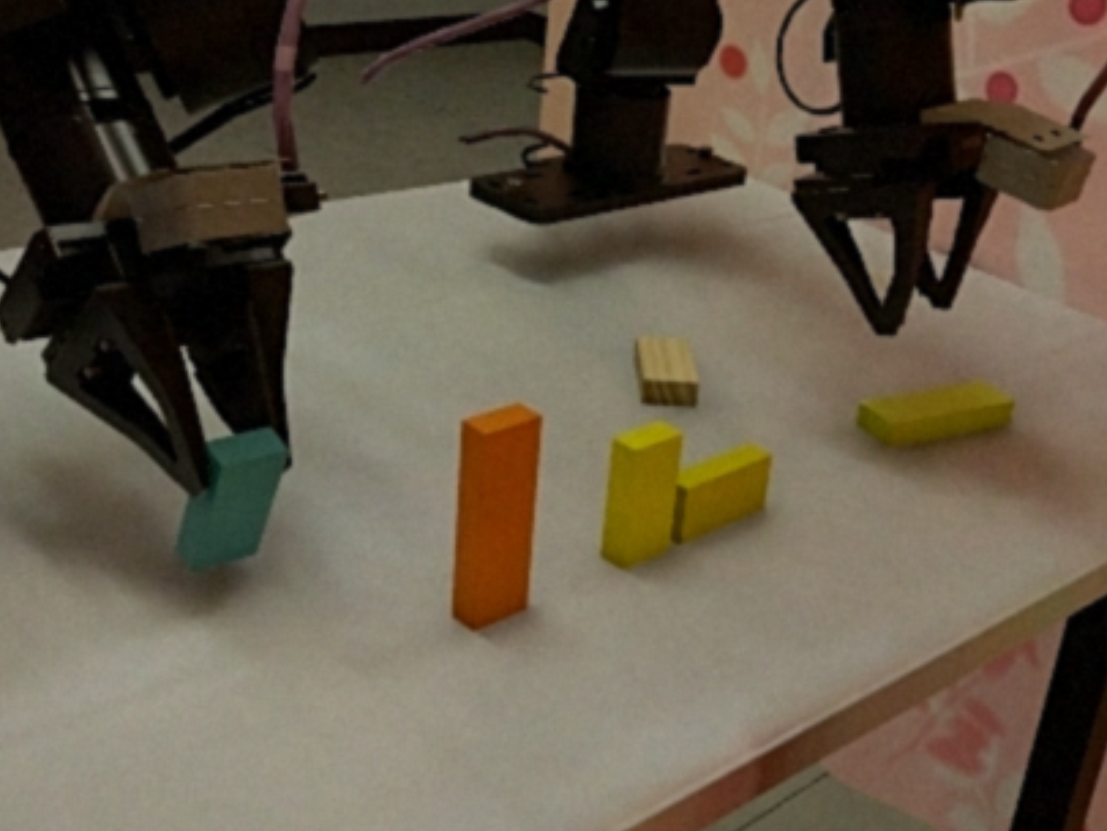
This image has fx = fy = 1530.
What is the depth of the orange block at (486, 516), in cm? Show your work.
Actual size ≈ 3.2 cm
Edge pixels: (455, 515), (533, 519)
Size in pixels = √((533 - 455)² + (519 - 515)²) = 78 px
Distance = focal length · actual size / size in pixels = 1530 · 3.2 / 78 = 62.8 cm
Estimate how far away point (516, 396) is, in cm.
80.7
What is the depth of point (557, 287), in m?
0.954
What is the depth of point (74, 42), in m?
0.600
